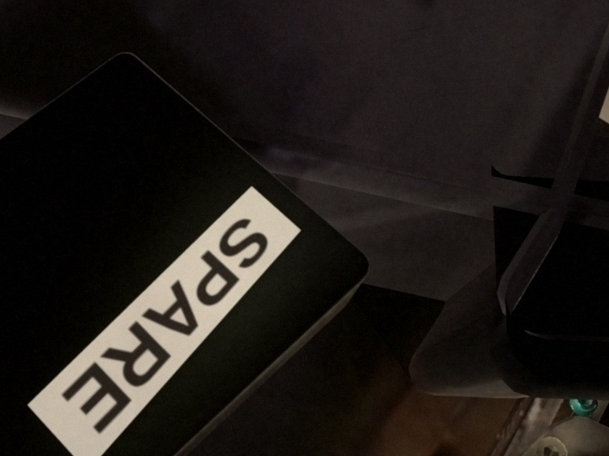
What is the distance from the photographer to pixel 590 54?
356 mm

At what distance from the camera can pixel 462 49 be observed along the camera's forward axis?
1.145ft

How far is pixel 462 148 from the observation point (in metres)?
0.329

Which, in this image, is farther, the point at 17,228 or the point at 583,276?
the point at 583,276

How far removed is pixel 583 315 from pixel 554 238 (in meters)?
0.034

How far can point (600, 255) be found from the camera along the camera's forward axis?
12.40 inches

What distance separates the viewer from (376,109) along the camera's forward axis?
0.333m

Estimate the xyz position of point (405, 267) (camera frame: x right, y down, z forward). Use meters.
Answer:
(0.059, 0.023, 0.430)

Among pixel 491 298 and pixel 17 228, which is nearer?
pixel 17 228

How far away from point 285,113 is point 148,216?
0.106 metres

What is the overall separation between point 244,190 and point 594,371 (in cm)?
15.5

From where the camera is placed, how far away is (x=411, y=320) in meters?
0.469

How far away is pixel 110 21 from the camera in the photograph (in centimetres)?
33.9

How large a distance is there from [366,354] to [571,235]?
0.180 metres

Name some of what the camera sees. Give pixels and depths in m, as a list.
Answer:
- box [65, 355]: 0.228 m

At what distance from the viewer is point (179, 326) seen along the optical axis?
231 millimetres

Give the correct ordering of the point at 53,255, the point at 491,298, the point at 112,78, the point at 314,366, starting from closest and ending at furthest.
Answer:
1. the point at 53,255
2. the point at 112,78
3. the point at 491,298
4. the point at 314,366

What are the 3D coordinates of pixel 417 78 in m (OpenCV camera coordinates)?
(0.052, -0.069, 0.340)
